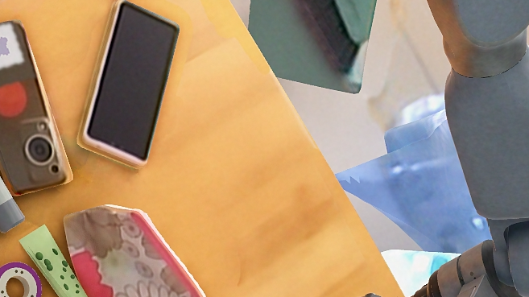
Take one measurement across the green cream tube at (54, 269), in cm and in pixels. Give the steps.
Physical span ≈ 2.6 cm
Edge pixels: (44, 276), (66, 262)
Span in pixels = √((66 - 44)² + (276 - 262)²) = 26 px
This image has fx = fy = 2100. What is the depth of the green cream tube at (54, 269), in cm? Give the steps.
Distance = focal length × physical span / span in pixels = 2100 × 2.6 / 26 = 210.0 cm
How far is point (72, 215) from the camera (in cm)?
208.2
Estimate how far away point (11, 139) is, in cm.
207.0
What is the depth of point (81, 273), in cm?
208.1
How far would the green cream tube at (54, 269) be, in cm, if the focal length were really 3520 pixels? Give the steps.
Distance = focal length × physical span / span in pixels = 3520 × 2.6 / 26 = 352.0 cm
